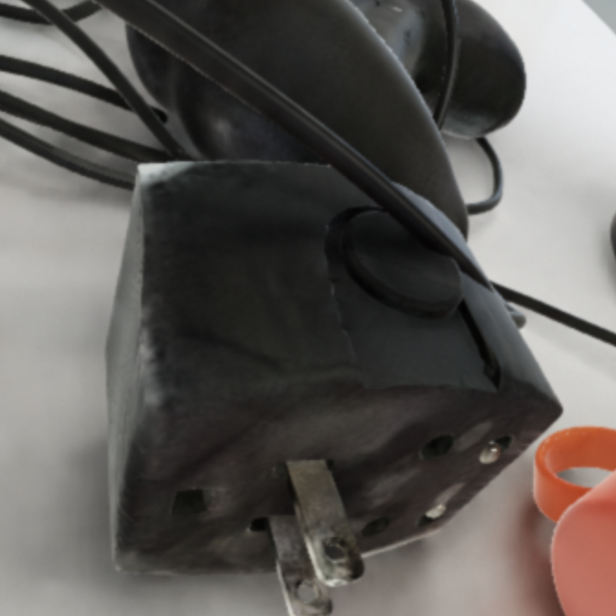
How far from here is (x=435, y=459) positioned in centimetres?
8.5

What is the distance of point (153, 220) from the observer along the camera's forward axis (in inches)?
3.48

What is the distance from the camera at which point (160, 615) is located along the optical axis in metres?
0.093

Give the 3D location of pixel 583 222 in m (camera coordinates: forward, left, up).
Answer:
(0.234, -0.115, 0.033)

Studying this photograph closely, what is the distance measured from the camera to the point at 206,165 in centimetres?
9.9

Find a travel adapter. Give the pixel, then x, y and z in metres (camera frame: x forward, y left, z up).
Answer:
(338, 444), at (0.075, -0.004, -0.019)

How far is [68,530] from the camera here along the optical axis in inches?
4.06

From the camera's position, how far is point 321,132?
0.295ft

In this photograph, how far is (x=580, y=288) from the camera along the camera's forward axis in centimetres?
19.6

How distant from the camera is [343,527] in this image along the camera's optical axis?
72mm
